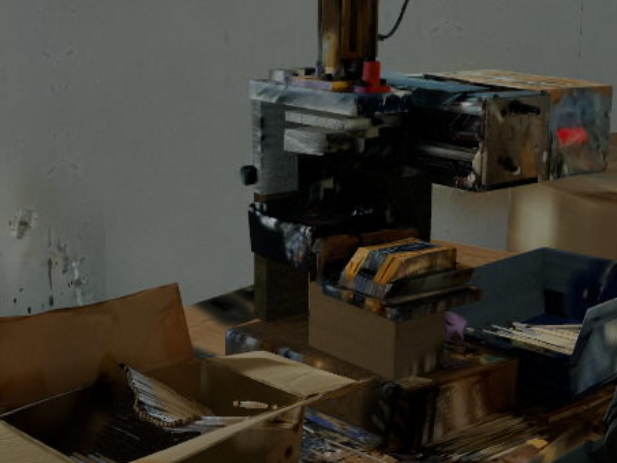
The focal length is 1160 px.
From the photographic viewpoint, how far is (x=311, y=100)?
167.1 centimetres

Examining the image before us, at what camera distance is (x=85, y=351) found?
136.2 centimetres

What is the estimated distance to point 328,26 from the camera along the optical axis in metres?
1.661

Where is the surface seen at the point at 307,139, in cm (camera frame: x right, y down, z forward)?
(-0.1, -13.3, 169.1)

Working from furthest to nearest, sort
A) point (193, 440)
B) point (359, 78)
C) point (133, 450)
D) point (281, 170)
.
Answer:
point (281, 170), point (359, 78), point (133, 450), point (193, 440)

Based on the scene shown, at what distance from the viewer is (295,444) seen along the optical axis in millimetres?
1345

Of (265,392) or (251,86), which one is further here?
(251,86)

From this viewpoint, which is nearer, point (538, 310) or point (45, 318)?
point (45, 318)

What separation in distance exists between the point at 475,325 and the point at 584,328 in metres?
0.302

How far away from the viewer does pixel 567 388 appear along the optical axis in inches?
70.07

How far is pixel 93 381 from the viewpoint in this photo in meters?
1.365

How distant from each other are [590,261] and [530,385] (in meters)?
0.384

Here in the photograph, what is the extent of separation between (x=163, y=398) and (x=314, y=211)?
46.7cm

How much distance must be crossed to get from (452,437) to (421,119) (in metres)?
0.478

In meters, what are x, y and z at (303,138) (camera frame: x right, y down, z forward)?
(-0.007, -0.136, 1.698)

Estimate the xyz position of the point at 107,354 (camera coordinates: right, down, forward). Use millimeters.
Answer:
(-237, 145, 1382)

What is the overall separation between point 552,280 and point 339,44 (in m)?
0.774

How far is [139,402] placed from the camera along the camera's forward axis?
1314 mm

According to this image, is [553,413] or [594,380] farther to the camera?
[594,380]

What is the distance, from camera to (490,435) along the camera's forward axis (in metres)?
1.627

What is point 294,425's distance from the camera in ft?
4.353

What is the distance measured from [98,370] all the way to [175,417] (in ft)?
0.376

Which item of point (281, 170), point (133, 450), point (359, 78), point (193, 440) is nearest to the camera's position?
point (193, 440)
